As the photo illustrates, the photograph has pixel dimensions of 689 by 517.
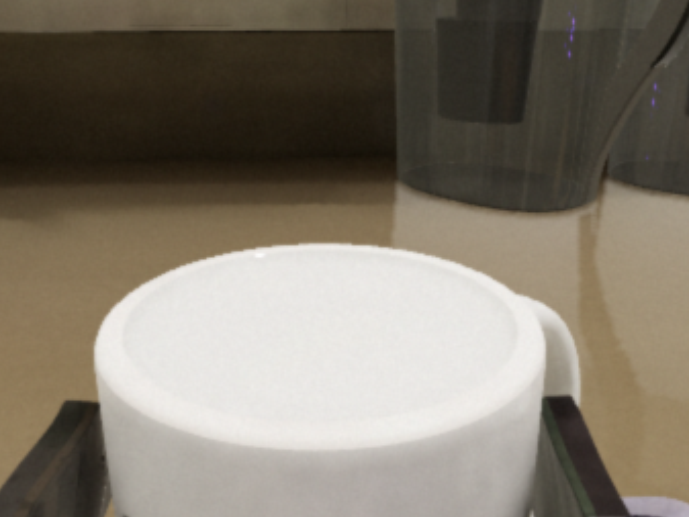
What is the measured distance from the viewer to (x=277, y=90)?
0.653 m

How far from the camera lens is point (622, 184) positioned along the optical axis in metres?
0.594

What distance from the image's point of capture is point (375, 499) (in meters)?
0.111

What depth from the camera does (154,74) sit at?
640mm

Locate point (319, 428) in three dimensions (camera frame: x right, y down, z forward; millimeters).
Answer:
(-3, 24, 110)

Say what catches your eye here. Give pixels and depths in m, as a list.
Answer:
- water pitcher (522,76): 0.490 m

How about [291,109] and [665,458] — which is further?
[291,109]

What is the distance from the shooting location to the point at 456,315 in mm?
149

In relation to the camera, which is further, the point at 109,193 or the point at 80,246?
the point at 109,193

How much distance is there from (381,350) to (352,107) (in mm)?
547

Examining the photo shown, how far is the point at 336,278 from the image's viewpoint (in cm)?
16.7

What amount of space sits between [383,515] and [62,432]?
61mm

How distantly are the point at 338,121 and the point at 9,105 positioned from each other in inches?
10.78

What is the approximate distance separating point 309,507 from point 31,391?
0.749 ft

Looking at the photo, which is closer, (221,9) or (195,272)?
(195,272)

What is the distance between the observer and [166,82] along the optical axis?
643mm

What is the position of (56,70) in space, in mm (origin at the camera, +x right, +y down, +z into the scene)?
(-236, -154, 632)

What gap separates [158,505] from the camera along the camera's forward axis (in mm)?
121
